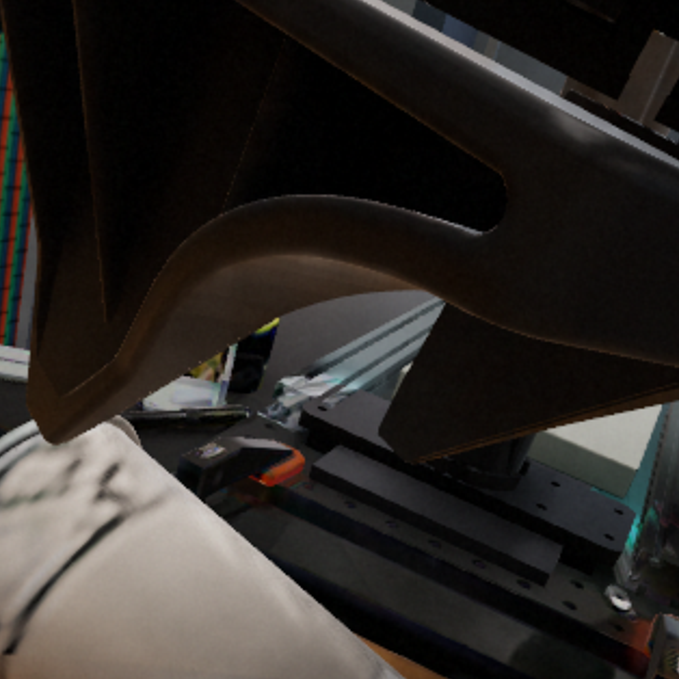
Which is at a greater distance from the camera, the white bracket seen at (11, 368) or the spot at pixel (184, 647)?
I think the white bracket seen at (11, 368).
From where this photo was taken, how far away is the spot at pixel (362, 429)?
Looks like 54 centimeters.
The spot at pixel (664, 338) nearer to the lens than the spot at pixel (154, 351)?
Yes.
